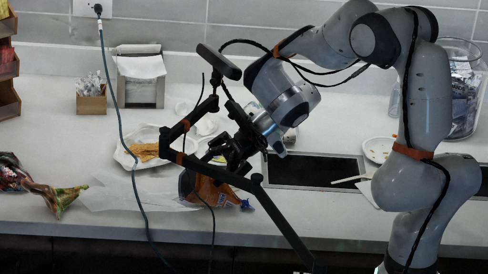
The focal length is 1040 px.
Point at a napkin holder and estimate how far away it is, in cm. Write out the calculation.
Pixel: (129, 64)
Edge pixels: (115, 76), (165, 76)
Span in pixels = 165 - 115 = 50 px
Real span ≈ 14.2 cm
Distance = focal length · real span / span in pixels = 1040 · 14.2 / 50 = 295.4 cm
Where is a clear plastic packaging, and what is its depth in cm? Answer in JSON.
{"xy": [99, 198], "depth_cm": 263.3}
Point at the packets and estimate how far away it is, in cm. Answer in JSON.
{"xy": [89, 87], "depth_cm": 297.9}
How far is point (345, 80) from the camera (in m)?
2.358
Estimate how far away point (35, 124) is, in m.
2.938
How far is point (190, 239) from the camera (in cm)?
259.9
